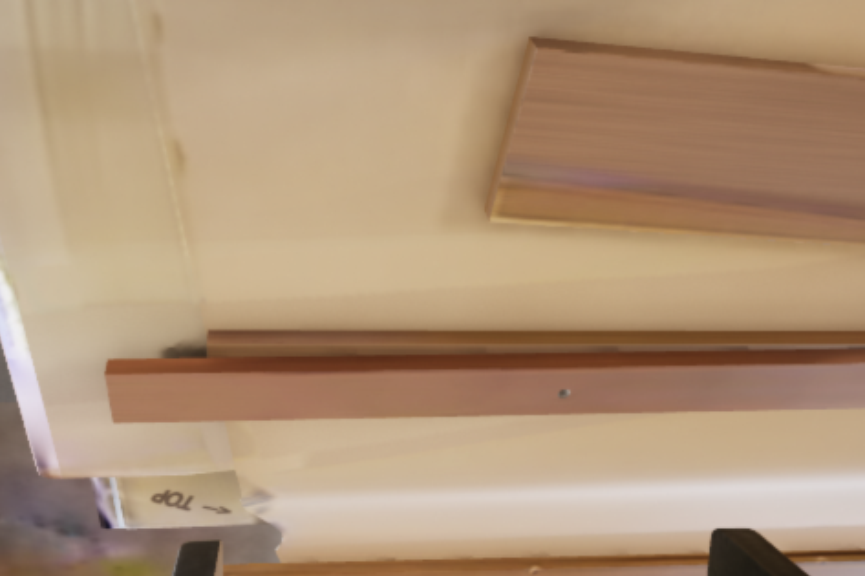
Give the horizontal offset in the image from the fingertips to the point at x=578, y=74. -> right by 5.4 in
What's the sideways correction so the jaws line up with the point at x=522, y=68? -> right by 4.2 in
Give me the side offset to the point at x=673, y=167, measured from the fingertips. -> right by 8.3 in
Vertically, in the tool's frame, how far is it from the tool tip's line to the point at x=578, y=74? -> up by 5.0 in
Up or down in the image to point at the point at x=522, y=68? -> up
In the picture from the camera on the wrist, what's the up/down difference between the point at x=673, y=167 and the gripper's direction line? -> up by 2.9 in
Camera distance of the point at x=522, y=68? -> approx. 20.2 in
